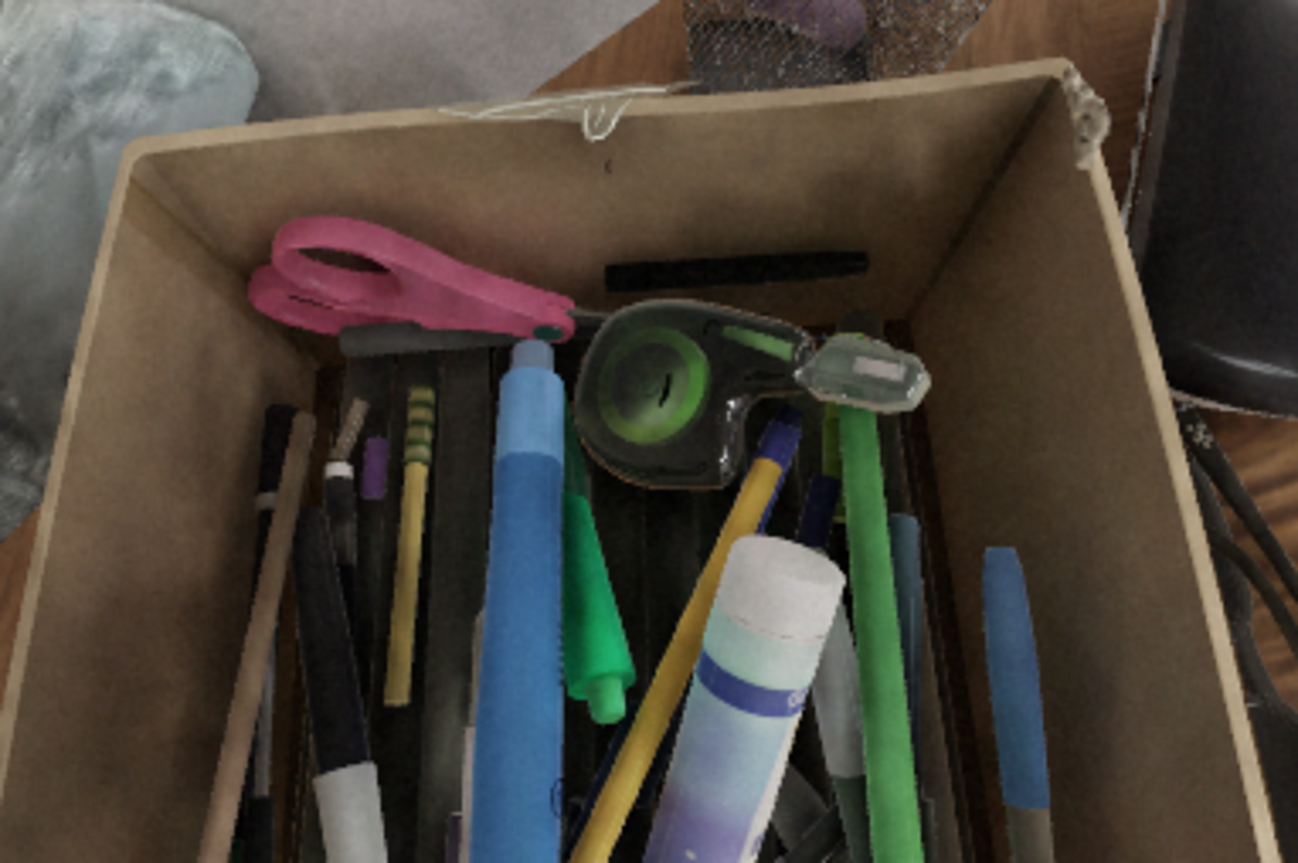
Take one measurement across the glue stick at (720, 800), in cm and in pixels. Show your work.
Physical size ≈ 2.1 cm
Edges: (666, 784), (771, 816)
Apparent size = √((771 − 666)² + (816 − 784)²) = 110 px
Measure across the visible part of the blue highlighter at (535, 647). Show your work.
Physical size ≈ 1.7 cm
Edges: (482, 645), (564, 649)
Apparent size = √((564 − 482)² + (649 − 645)²) = 82 px
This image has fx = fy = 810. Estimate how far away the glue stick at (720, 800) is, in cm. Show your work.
Depth = focal length × physical size / apparent size = 810 × 2.1 / 110 = 15.5 cm
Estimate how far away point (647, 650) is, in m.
0.218
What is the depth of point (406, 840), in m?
0.197
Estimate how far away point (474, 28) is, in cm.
85.6
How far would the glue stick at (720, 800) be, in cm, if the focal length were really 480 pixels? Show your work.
Depth = focal length × physical size / apparent size = 480 × 2.1 / 110 = 9.2 cm
